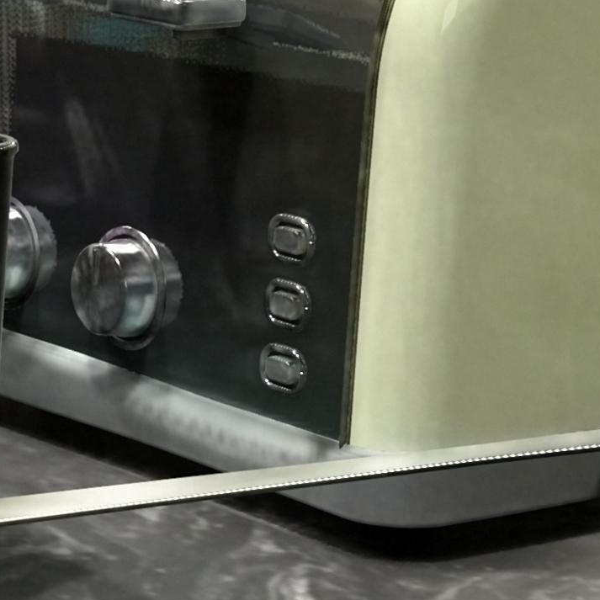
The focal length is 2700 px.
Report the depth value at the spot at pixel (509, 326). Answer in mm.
681 millimeters

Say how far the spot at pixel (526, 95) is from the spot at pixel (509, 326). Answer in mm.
58 millimeters

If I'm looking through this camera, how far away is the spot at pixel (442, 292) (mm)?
667 millimeters

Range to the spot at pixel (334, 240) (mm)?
677 millimeters

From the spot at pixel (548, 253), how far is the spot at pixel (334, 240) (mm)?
55 millimeters

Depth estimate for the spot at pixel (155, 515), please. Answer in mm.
712 millimeters

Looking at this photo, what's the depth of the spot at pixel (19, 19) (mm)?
770 millimeters

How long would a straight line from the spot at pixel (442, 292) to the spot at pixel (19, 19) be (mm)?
172 millimeters

